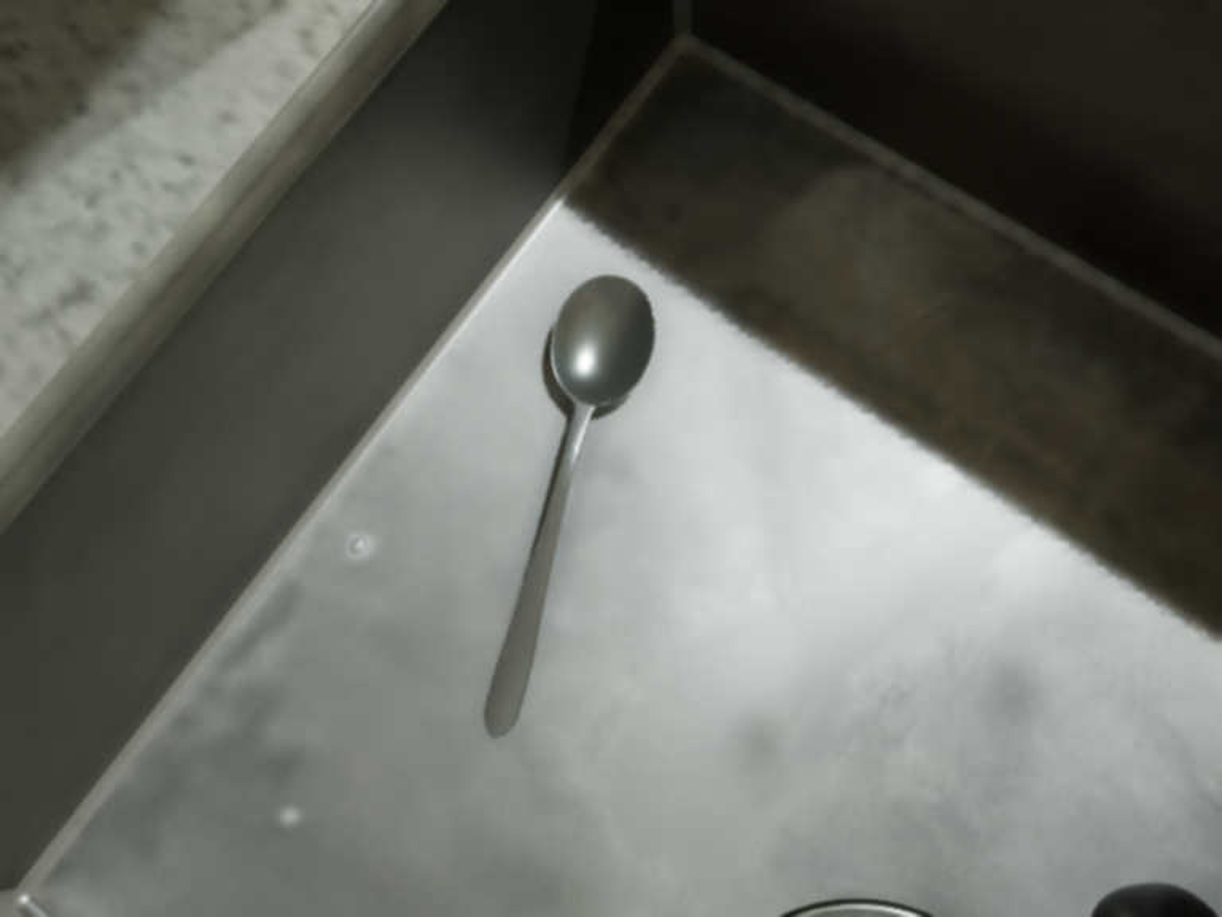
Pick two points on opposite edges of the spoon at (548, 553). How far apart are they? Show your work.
Real size ≈ 16.3 cm
Edge pixels: (504, 733), (618, 277)
Apparent size = sqrt((618 - 504)^2 + (733 - 277)^2) = 470 px
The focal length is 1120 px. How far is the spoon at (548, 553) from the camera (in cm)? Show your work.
Distance from the camera = focal length * real size / apparent size = 1120 * 16.3 / 470 = 38.8 cm
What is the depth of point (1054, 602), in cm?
37.3
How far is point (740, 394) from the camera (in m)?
0.397
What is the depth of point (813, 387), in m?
0.395
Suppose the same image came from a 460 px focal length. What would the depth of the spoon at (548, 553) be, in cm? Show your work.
Distance from the camera = focal length * real size / apparent size = 460 * 16.3 / 470 = 16.0 cm
